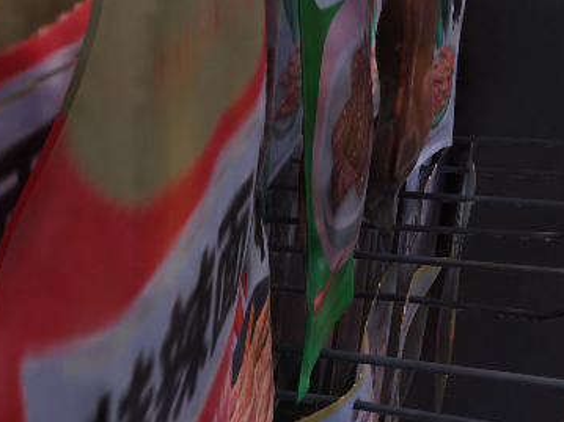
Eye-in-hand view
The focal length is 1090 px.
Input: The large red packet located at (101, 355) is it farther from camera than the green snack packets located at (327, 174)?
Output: No
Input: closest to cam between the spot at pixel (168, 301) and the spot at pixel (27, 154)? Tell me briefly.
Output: The spot at pixel (168, 301) is nearer the lens.
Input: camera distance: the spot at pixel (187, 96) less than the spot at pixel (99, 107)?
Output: No
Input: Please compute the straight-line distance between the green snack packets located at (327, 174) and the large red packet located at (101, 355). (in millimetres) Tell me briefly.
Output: I get 365 mm.
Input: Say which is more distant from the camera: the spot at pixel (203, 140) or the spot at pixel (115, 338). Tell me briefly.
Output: My answer is the spot at pixel (203, 140).
